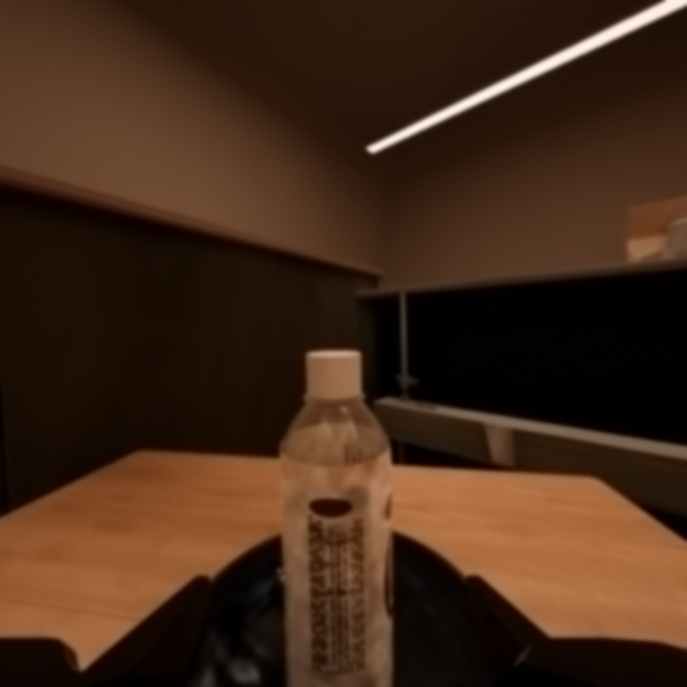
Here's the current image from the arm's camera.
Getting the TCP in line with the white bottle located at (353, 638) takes 1 cm right and 7 cm down.
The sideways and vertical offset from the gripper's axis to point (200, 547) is 15 cm left and 15 cm down.
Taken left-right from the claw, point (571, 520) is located 28 cm right.
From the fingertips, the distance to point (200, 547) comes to 30 cm.
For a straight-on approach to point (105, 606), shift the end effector 20 cm left and 15 cm down.
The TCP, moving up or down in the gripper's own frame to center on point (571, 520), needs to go 15 cm down.
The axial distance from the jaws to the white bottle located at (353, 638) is 4 cm.
